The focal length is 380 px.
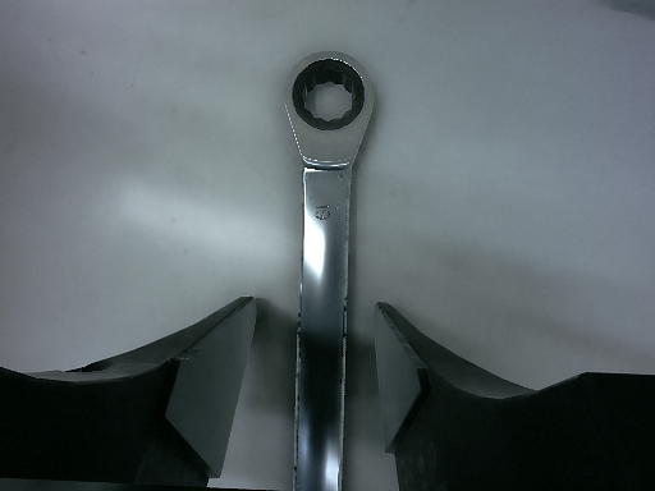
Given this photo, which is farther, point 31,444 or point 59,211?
point 59,211

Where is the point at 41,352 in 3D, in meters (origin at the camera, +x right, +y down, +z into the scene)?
(-0.119, 0.044, 0.157)

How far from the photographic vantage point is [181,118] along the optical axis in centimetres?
16.1

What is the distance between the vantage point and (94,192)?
160 mm

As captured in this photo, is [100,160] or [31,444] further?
[100,160]

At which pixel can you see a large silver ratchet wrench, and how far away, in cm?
[315,409], 14.3 cm

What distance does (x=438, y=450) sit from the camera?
0.248 ft

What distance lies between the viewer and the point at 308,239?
5.79 inches

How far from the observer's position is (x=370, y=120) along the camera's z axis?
15.9 centimetres

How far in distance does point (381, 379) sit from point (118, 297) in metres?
0.11

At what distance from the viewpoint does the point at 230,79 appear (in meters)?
0.16

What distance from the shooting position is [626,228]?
15.4 centimetres

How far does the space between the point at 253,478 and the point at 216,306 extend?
71 mm

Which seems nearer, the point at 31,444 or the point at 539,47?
the point at 31,444

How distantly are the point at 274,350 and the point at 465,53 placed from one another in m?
0.15

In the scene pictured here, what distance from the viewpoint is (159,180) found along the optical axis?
0.524ft

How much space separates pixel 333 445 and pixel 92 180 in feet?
0.48

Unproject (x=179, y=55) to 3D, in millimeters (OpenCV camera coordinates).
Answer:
(-64, -82, 163)
